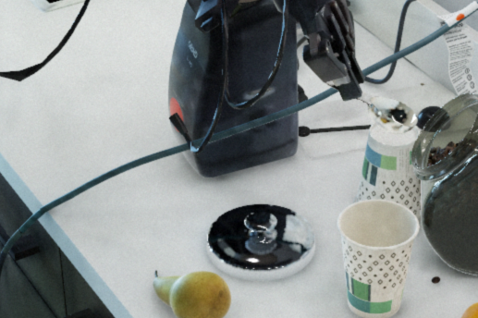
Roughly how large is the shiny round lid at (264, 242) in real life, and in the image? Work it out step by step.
True size ~ 12.7 cm
Edges: (207, 242), (315, 242)
Apparent size = 315 - 207 = 108 px
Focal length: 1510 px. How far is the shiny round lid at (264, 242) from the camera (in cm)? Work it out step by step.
Distance = focal length * true size / apparent size = 1510 * 12.7 / 108 = 177.6 cm
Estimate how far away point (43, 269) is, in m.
2.022
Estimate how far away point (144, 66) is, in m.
2.157
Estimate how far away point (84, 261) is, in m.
1.808
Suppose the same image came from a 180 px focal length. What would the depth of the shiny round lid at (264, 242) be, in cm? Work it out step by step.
Distance = focal length * true size / apparent size = 180 * 12.7 / 108 = 21.2 cm
